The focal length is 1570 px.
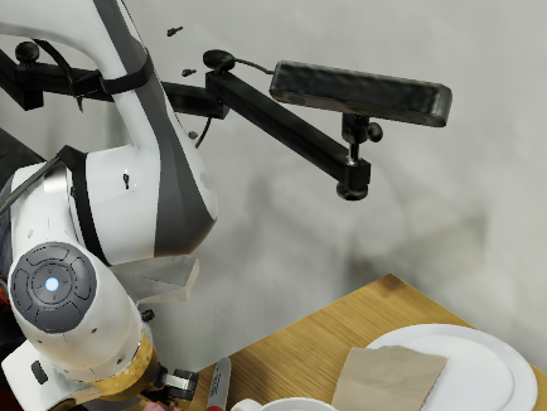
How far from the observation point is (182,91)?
5.616 ft

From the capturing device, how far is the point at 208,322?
217.6 centimetres

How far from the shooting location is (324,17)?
1.753 meters

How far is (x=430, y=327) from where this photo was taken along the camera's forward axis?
167.2 cm

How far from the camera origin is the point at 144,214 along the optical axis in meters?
1.277

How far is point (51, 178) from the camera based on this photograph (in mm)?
1291

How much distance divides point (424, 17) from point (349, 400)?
40.3 centimetres

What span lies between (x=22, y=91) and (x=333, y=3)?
361 millimetres

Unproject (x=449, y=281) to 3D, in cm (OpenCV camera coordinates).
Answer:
(19.6, 8.5, 174.6)

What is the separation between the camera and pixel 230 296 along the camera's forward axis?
2110mm

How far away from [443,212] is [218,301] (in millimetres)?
513

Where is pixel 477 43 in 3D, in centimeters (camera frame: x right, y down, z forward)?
(20.5, -16.3, 158.3)

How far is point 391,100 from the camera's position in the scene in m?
1.459
